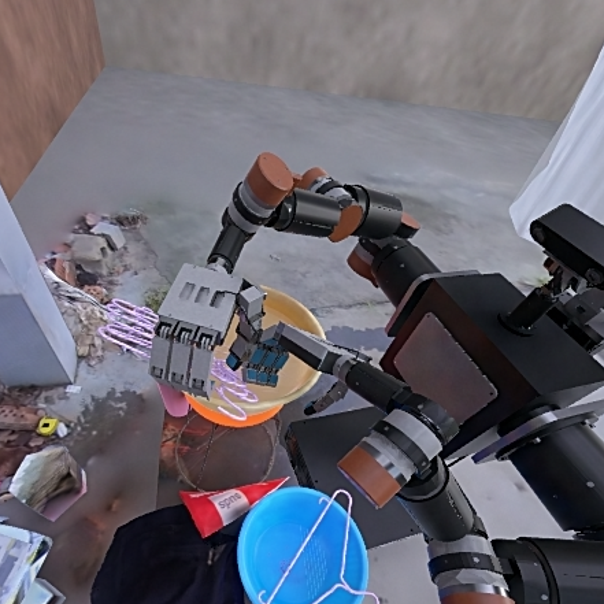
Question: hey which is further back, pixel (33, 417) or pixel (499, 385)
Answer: pixel (33, 417)

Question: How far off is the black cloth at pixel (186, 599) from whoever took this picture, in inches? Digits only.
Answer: 24.4

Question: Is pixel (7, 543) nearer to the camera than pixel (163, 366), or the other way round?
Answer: pixel (163, 366)

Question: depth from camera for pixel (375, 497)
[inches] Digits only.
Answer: 13.1

